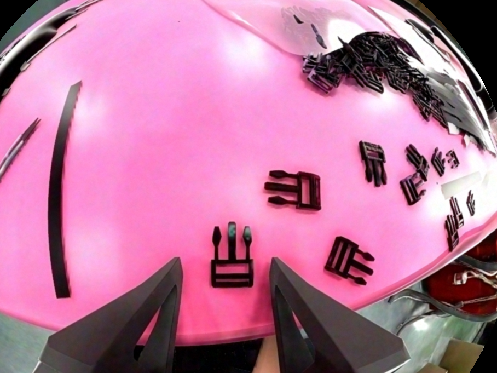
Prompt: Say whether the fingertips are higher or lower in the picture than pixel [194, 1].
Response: In the picture, the fingertips appear lower than pixel [194, 1].

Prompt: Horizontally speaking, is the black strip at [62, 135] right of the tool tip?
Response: no

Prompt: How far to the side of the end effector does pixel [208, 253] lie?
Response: Looks like 0.010 m to the left.

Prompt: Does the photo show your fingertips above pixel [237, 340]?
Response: Yes.

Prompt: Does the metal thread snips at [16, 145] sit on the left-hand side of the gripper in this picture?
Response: yes

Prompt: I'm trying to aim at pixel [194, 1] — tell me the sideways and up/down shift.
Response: I'd say 0.052 m to the left and 0.282 m up.

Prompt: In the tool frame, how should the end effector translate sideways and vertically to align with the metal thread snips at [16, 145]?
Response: The alignment correction needed for the metal thread snips at [16, 145] in the tool frame is 0.245 m to the left and 0.084 m up.

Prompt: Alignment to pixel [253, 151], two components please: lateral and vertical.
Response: That's 0.017 m to the right and 0.050 m up.

